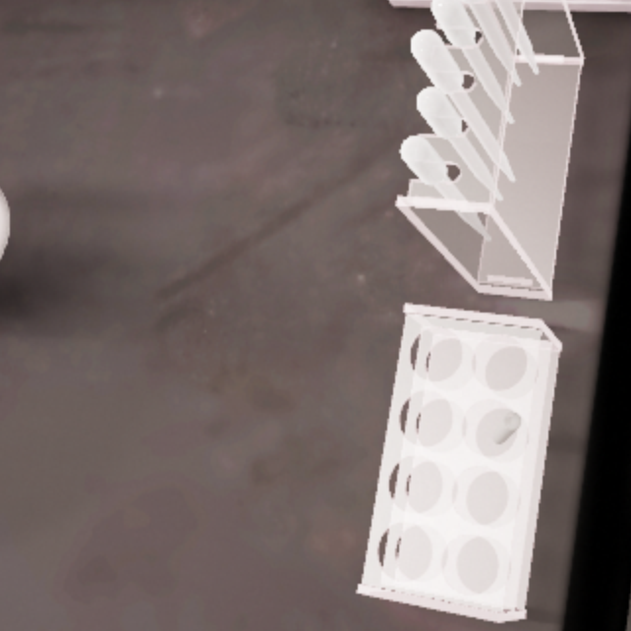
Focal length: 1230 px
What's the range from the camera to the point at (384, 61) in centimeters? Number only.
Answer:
79.5
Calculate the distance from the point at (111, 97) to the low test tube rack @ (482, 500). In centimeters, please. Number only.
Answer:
38.3
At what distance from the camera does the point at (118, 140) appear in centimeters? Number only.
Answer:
85.1
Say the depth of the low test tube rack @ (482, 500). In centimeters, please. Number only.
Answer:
71.3
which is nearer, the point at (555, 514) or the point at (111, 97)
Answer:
point at (555, 514)
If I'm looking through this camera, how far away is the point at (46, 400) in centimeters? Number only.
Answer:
82.9
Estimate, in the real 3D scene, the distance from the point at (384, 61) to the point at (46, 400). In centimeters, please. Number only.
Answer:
31.8
